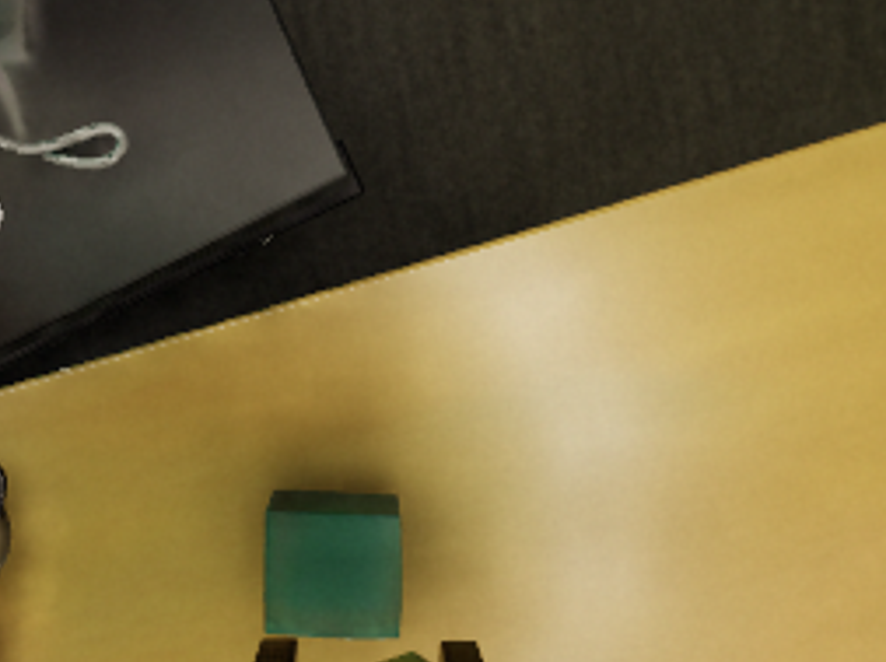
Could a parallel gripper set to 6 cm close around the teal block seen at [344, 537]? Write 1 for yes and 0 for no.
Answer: 1
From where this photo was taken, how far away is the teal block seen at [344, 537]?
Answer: 17.7 cm
